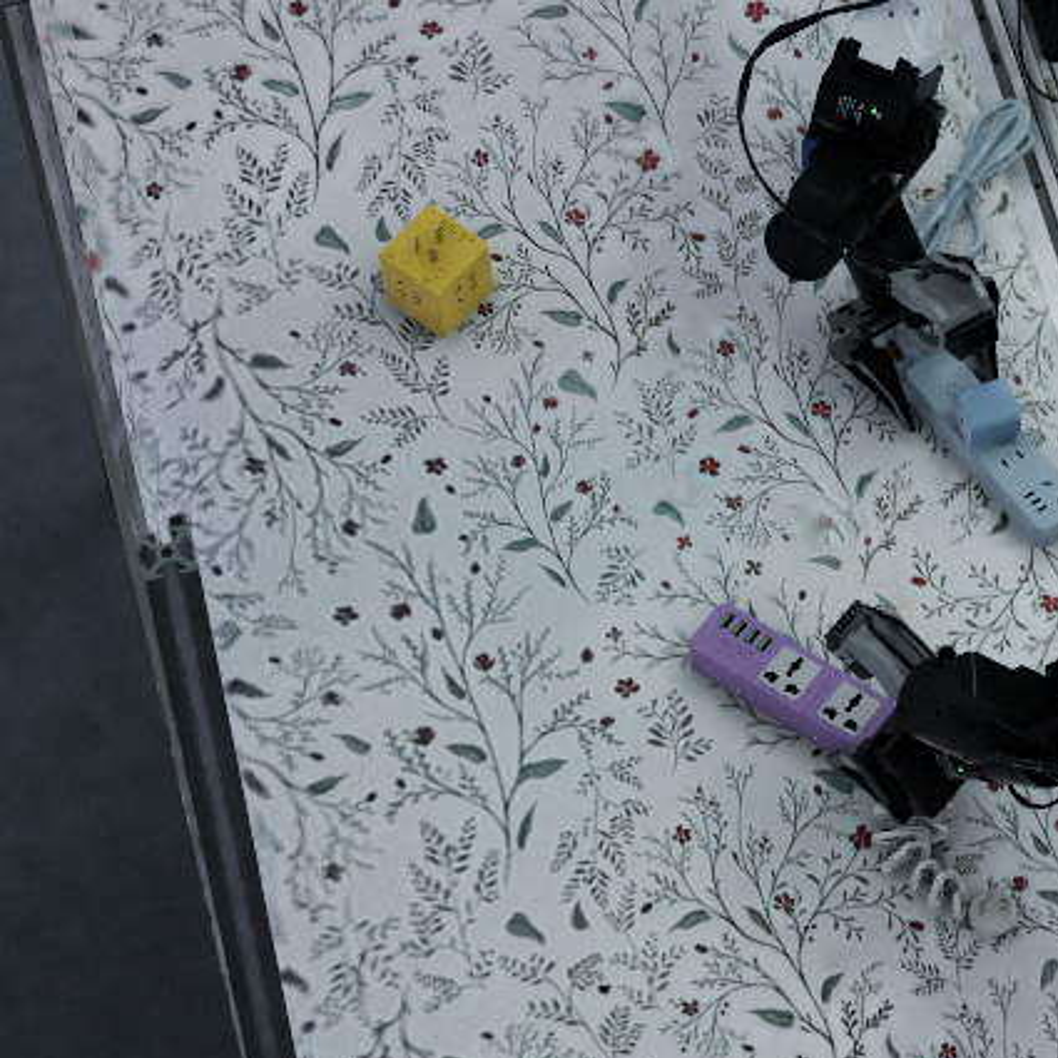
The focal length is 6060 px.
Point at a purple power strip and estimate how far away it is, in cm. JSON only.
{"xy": [782, 690], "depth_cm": 427.0}
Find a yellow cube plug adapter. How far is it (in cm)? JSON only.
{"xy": [414, 265], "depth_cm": 442.3}
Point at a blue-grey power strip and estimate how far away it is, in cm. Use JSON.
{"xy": [1034, 494], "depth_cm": 436.2}
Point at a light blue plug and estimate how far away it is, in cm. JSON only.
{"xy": [989, 402], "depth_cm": 436.9}
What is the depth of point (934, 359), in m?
4.424
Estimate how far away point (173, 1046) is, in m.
5.008
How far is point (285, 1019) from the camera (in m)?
3.639
